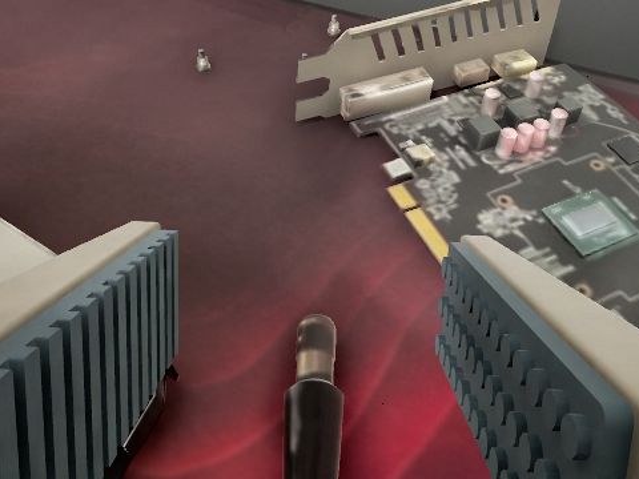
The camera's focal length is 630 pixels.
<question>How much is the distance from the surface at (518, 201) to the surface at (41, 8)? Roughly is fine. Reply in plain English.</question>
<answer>The estimated distance from the surface at (41, 8) to the surface at (518, 201) is 24 cm.</answer>
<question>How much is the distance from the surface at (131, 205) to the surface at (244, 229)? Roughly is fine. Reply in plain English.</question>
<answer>The estimated distance from the surface at (244, 229) to the surface at (131, 205) is 4 cm.</answer>
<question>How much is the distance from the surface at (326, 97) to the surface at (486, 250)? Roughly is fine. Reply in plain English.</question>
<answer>The estimated distance from the surface at (486, 250) to the surface at (326, 97) is 18 cm.</answer>
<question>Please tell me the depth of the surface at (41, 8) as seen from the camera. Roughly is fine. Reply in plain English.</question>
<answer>Along the camera's viewing axis, the surface at (41, 8) is 31 cm out.</answer>
